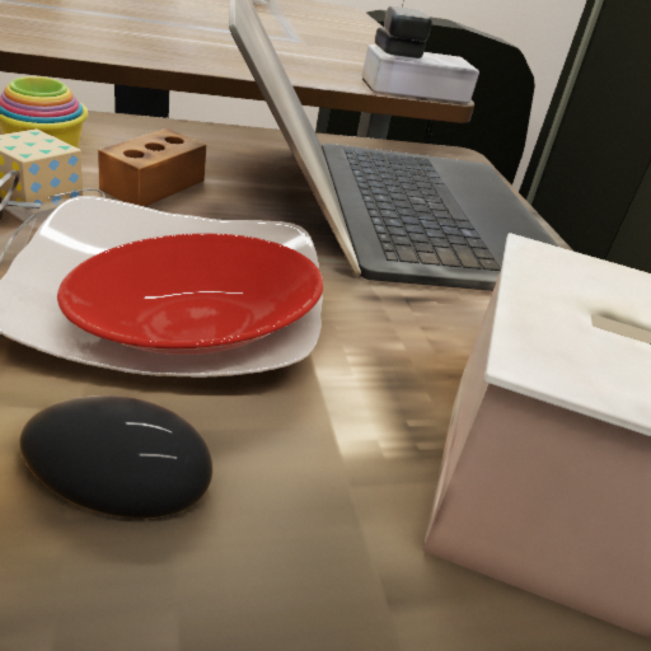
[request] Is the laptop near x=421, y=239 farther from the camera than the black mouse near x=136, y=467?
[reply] yes
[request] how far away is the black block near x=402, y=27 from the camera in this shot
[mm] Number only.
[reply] 821
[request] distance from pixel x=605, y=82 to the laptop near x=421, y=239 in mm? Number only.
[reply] 2125
